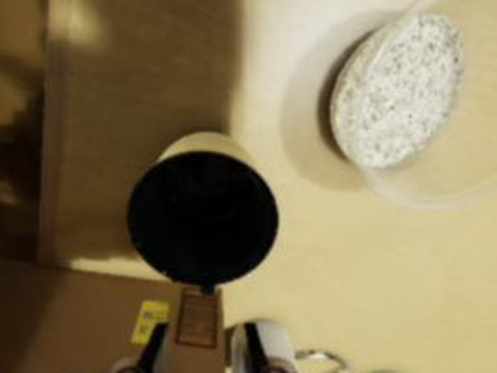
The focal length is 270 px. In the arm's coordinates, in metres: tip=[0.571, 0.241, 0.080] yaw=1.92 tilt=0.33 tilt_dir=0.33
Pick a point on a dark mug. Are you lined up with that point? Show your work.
Dark mug: pixel (217, 238)
Going straight down, the gripper lands at: (212, 223)
Offset right in the picture ≈ 0.005 m
Offset up in the picture ≈ -0.001 m
Picture right, in the arm's axes = (cos(yaw), sin(yaw)) = (cos(1.92), sin(1.92)) = (-0.342, 0.940)
Picture up, in the arm's axes = (-sin(yaw), cos(yaw)) = (-0.940, -0.342)
Move = offset right * picture right + offset up * picture up = 0.005 * (-0.342, 0.940) + (-0.001) * (-0.940, -0.342) = (-0.001, 0.005) m
New position = tip + move = (0.571, 0.241) + (-0.001, 0.005) = (0.570, 0.246) m
Distance to move = sqrt((-0.001)^2 + 0.005^2) = 0.005 m
Lined up (within 0.02 m)? 0.005 < 0.02, so yes
